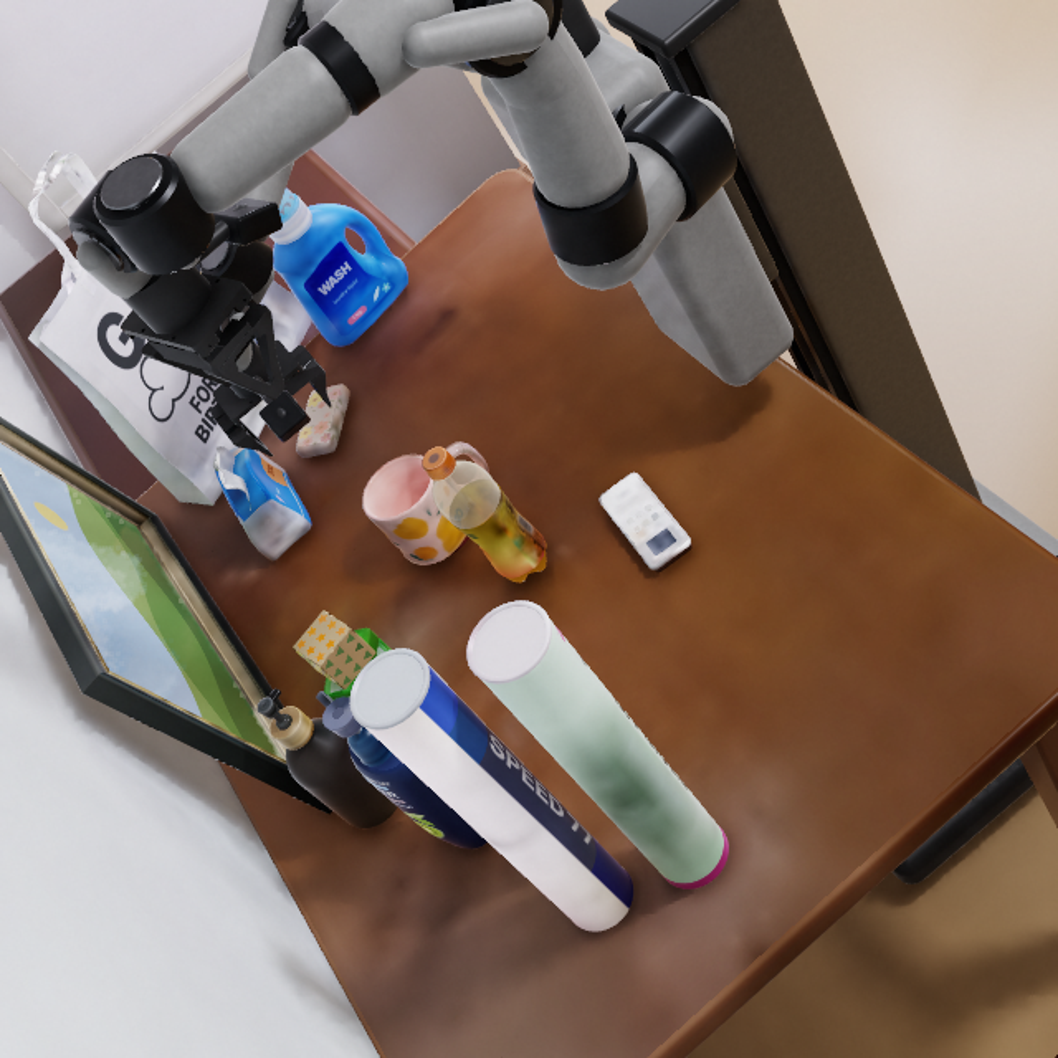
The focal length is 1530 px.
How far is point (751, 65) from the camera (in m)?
1.45
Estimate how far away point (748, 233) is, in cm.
154.6
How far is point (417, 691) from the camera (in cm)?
115.9
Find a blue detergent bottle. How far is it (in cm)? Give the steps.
Location: (334, 290)
Endpoints: (294, 295), (378, 230)
Apparent size = √((378 − 294)² + (295 − 230)²) = 106 px
Actual size ≈ 14.7 cm
Distance = focal length × actual size / apparent size = 1530 × 14.7 / 106 = 212.2 cm
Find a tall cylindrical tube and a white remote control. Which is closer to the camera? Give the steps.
Tall cylindrical tube: at (614, 776), depth ≈ 124.6 cm
White remote control: at (670, 541), depth ≈ 163.4 cm
Depths: 124.6 < 163.4
Closer to the camera: tall cylindrical tube
